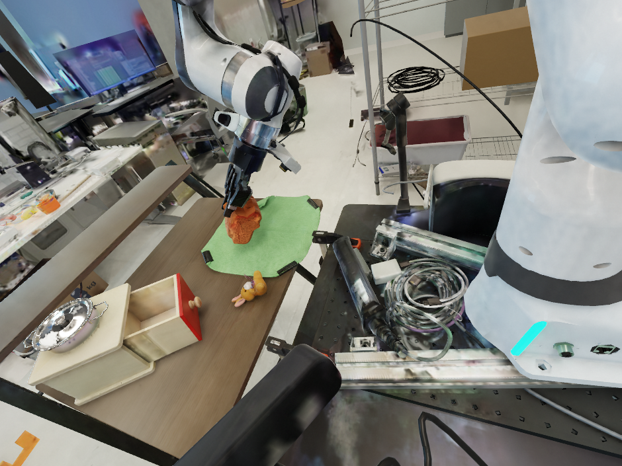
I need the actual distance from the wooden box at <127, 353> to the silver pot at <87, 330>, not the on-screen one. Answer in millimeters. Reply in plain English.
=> The silver pot at <87, 330> lies at a distance from the wooden box at <127, 353> of about 77 mm.
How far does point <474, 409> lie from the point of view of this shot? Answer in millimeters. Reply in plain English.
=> The camera sees point <474, 409> at a depth of 385 mm.
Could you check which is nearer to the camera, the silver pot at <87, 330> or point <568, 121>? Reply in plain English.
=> Of the silver pot at <87, 330> and point <568, 121>, the camera is closer to point <568, 121>.
